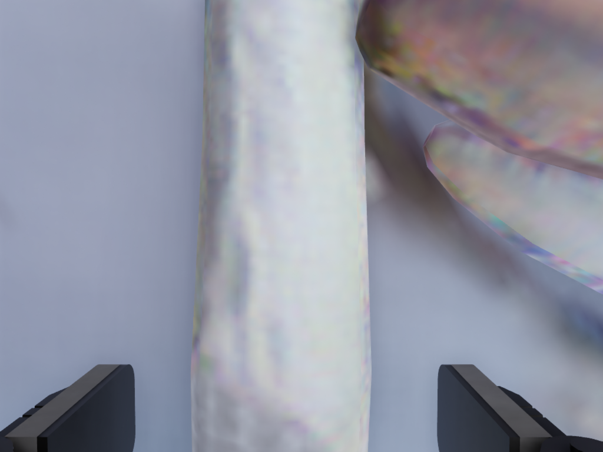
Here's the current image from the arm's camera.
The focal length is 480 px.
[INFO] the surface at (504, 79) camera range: 8.0 cm
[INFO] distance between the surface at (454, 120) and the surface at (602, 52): 3.0 cm
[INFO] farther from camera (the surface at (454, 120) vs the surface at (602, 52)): The surface at (454, 120)
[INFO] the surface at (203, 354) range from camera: 9.3 cm
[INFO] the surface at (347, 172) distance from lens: 9.3 cm
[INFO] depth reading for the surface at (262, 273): 8.7 cm
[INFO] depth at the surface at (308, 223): 8.8 cm
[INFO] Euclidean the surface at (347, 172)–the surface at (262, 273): 2.5 cm
